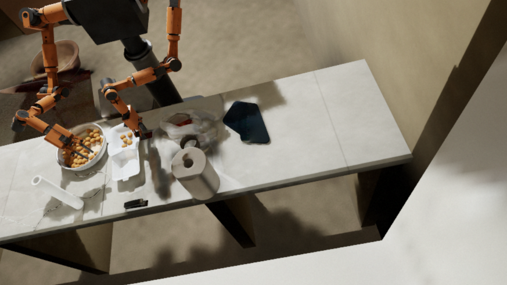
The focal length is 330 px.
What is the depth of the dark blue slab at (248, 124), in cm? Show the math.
True size ≈ 14.9 cm
Edges: (239, 134), (260, 112)
Apparent size = sqrt((260 - 239)^2 + (134 - 112)^2) = 30 px
Distance from the camera = focal length * true size / apparent size = 330 * 14.9 / 30 = 163.9 cm
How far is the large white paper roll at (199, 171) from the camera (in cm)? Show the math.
True size ≈ 13.9 cm
Edges: (181, 183), (210, 164)
Apparent size = sqrt((210 - 181)^2 + (183 - 164)^2) = 35 px
Distance from the camera = focal length * true size / apparent size = 330 * 13.9 / 35 = 131.1 cm
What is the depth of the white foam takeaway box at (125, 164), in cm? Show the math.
True size ≈ 12.8 cm
Edges: (112, 164), (139, 164)
Apparent size = 139 - 112 = 27 px
Distance from the camera = focal length * true size / apparent size = 330 * 12.8 / 27 = 156.4 cm
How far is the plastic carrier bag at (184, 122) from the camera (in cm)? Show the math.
True size ≈ 28.1 cm
Edges: (160, 128), (215, 116)
Apparent size = sqrt((215 - 160)^2 + (128 - 116)^2) = 56 px
Distance from the camera = focal length * true size / apparent size = 330 * 28.1 / 56 = 165.6 cm
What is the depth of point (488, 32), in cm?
74.8
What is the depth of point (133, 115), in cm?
153.6
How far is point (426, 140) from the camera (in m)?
1.178
